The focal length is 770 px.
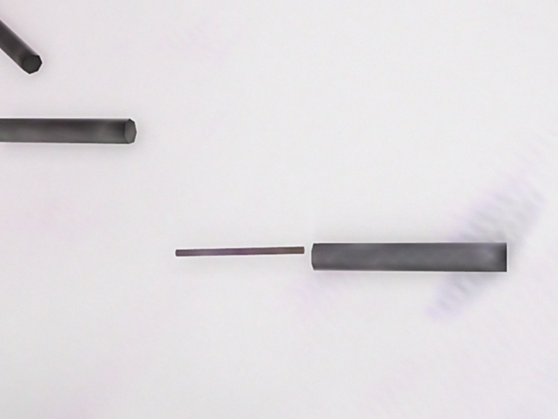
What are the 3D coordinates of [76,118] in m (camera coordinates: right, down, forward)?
(-0.054, -0.024, 0.203)

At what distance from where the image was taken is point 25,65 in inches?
8.56

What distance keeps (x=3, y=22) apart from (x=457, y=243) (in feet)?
0.495

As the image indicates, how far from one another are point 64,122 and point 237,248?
64 millimetres

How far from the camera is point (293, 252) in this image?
6.74 inches

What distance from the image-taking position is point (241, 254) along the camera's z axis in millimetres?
175

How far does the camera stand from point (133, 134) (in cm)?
20.1

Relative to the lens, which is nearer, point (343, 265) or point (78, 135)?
point (343, 265)

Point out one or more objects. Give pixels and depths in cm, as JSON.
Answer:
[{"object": "dark grey rod", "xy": [488, 251], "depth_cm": 15.8}]

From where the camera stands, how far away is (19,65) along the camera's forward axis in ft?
0.717

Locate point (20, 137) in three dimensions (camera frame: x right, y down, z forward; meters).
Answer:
(-0.071, -0.020, 0.207)

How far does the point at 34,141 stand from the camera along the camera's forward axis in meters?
0.207

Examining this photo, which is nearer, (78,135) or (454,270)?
(454,270)

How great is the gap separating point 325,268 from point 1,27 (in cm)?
12.7

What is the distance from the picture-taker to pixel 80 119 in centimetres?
20.2

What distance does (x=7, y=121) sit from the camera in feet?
0.683
